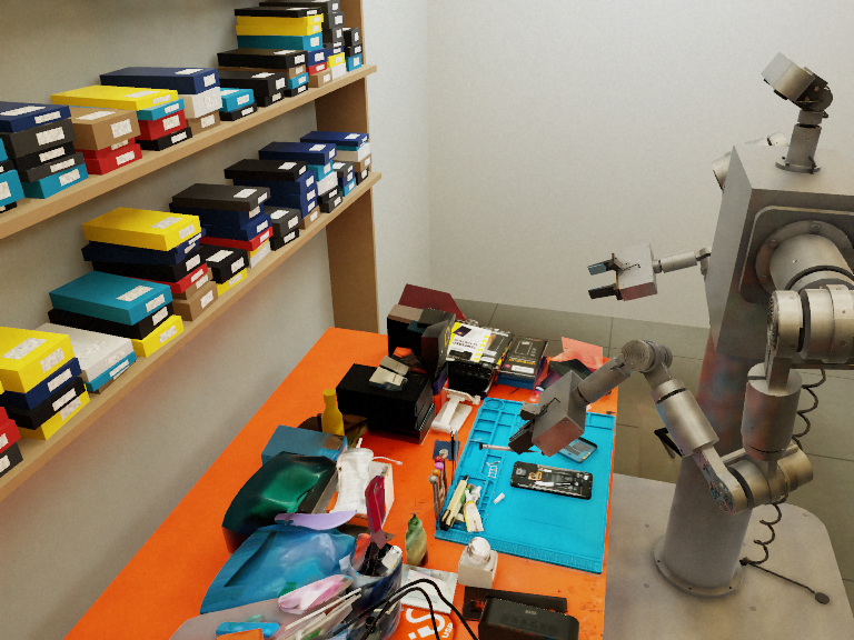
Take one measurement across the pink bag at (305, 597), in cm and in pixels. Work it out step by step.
True size ≈ 10.5 cm
Edges: (281, 609), (349, 576)
Size in pixels = √((349 − 281)² + (609 − 576)²) = 76 px
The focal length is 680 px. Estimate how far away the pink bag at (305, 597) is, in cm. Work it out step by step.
Distance from the camera = focal length × true size / size in pixels = 680 × 10.5 / 76 = 93.9 cm
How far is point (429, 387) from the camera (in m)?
1.53
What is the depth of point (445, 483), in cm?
130.1
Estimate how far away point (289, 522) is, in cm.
111.9
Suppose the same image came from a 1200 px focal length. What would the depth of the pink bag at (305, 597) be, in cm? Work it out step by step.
Distance from the camera = focal length × true size / size in pixels = 1200 × 10.5 / 76 = 165.8 cm
